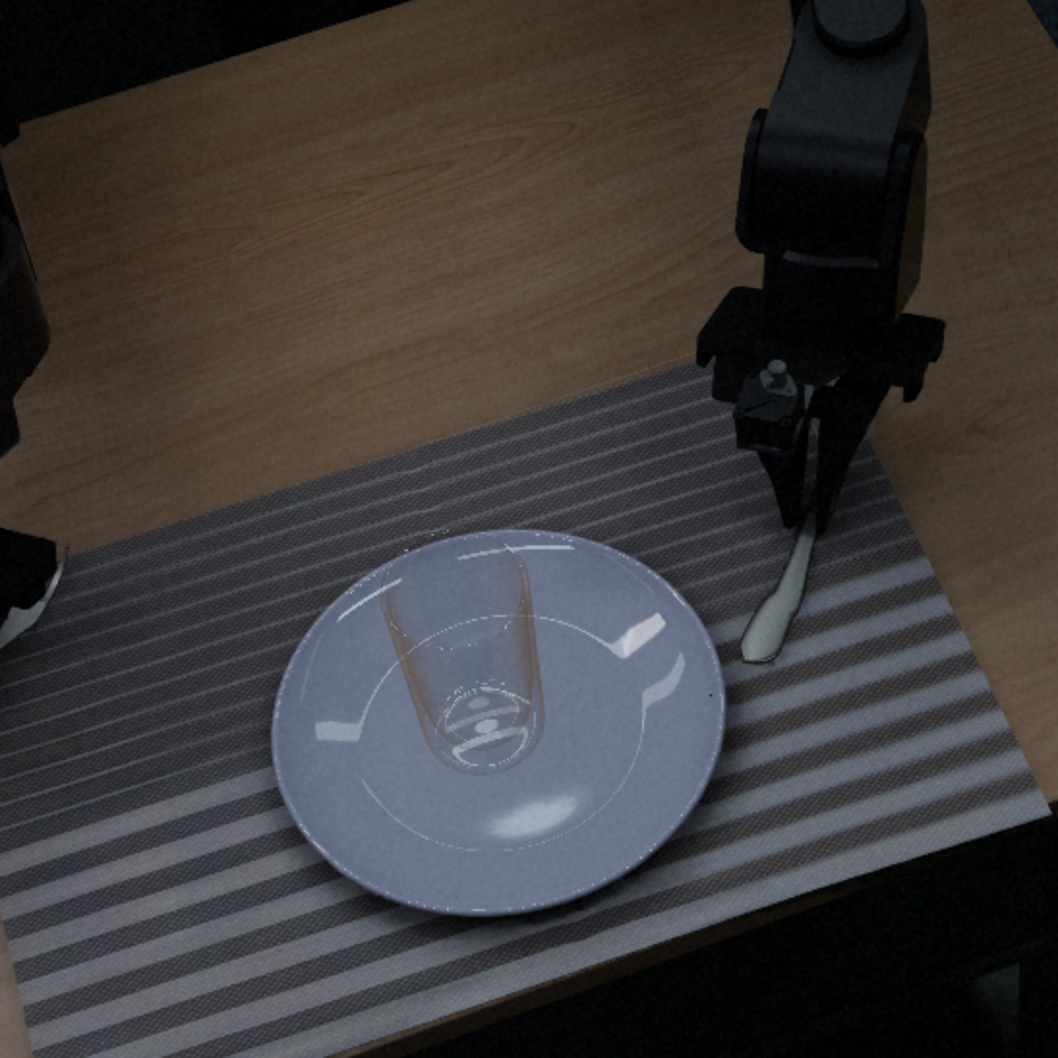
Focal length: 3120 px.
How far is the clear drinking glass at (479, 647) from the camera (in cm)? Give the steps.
Real size ≈ 5.8 cm
Edge pixels: (404, 673), (533, 630)
Apparent size = √((533 - 404)² + (673 - 630)²) = 136 px
Depth = focal length × real size / apparent size = 3120 × 5.8 / 136 = 133.1 cm
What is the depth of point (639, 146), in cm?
162.4
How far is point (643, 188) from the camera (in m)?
1.606
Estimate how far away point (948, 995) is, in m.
2.115
